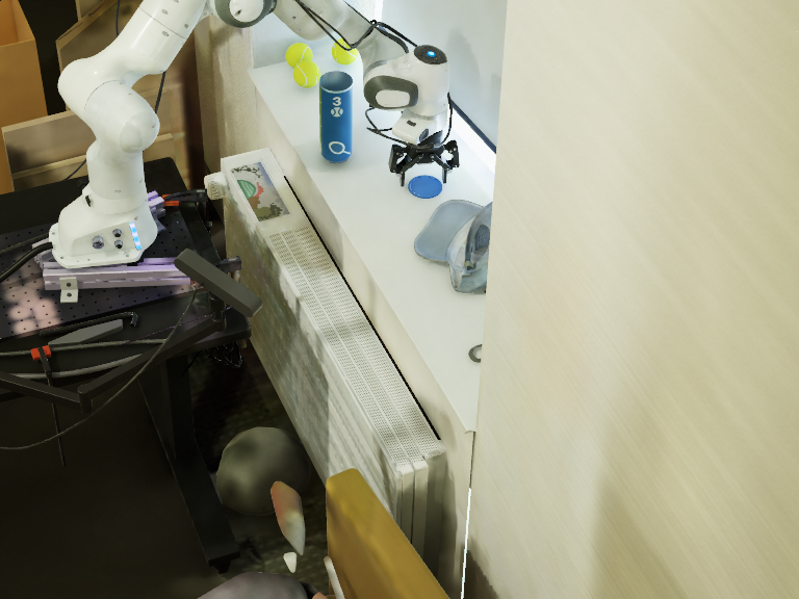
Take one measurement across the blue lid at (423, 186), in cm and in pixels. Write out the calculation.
Real size ~ 7.5 cm
Edges: (407, 186), (442, 186)
Apparent size = 442 - 407 = 35 px
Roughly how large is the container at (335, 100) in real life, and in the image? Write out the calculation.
Real size ~ 20.9 cm
Edges: (336, 70), (336, 163)
Apparent size = 163 - 70 = 93 px
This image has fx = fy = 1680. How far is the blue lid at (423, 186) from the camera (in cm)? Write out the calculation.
Distance from the camera = focal length * real size / apparent size = 1680 * 7.5 / 35 = 360.0 cm
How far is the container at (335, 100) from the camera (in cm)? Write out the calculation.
Distance from the camera = focal length * real size / apparent size = 1680 * 20.9 / 93 = 377.5 cm
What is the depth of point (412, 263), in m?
3.504
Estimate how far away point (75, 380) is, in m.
3.321
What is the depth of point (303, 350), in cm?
373.8
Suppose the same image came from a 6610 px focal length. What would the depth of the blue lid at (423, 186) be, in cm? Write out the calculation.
Distance from the camera = focal length * real size / apparent size = 6610 * 7.5 / 35 = 1416.4 cm
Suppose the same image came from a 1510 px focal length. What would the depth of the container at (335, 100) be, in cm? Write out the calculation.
Distance from the camera = focal length * real size / apparent size = 1510 * 20.9 / 93 = 339.3 cm
